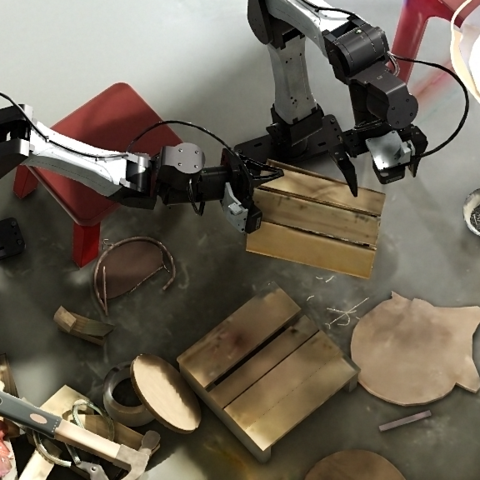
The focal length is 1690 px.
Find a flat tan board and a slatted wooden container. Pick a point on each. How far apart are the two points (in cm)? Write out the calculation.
Flat tan board: pixel (437, 342), depth ~ 293.0 cm
Slatted wooden container: pixel (302, 188), depth ~ 282.0 cm
Gap in the image plane ~ 35.7 cm
Depth gap = 293.0 - 282.0 = 11.0 cm
Straight-line distance = sqrt(gap in the image plane**2 + depth gap**2) = sqrt(35.7**2 + 11.0**2) = 37.4 cm
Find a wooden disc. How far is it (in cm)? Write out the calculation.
Location: (167, 394)
Opposite edges: (132, 360), (198, 426)
Apparent span = sqrt((198 - 132)**2 + (426 - 360)**2) = 93 px
Physical span ~ 15.6 cm
Distance from the camera = focal length * physical span / apparent span = 1690 * 15.6 / 93 = 283.5 cm
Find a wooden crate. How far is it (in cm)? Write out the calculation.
Location: (304, 383)
Opposite edges: (215, 414), (319, 328)
Apparent span = sqrt((319 - 215)**2 + (414 - 328)**2) = 135 px
Physical span ~ 22.8 cm
Distance from the camera = focal length * physical span / apparent span = 1690 * 22.8 / 135 = 285.4 cm
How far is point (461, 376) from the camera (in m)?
2.90
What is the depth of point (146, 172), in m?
2.78
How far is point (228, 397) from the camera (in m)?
2.83
